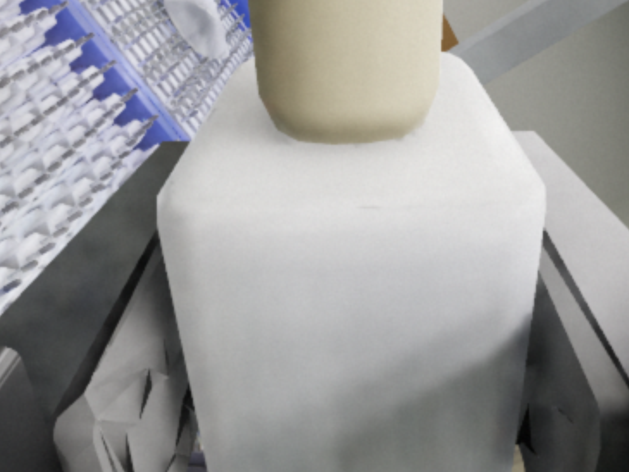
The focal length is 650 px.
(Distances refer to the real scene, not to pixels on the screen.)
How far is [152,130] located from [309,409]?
0.577 meters

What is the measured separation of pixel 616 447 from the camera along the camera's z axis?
0.102ft

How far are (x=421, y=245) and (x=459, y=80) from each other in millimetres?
27

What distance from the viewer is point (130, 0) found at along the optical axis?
0.671 m

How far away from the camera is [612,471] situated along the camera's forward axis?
0.104 ft

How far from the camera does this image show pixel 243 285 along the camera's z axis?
0.124 ft

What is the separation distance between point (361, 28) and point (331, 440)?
0.027m

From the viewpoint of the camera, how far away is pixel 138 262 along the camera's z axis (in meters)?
0.046

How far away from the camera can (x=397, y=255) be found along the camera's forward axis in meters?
0.036

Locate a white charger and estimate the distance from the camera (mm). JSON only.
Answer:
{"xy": [295, 372], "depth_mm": 40}

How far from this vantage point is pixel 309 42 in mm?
41

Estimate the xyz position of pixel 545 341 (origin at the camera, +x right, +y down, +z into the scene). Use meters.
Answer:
(0.014, 0.007, 0.039)

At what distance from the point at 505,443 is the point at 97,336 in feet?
0.092

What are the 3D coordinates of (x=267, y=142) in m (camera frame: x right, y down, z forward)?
(-0.003, -0.007, 0.046)

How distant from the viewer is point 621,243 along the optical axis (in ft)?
0.144
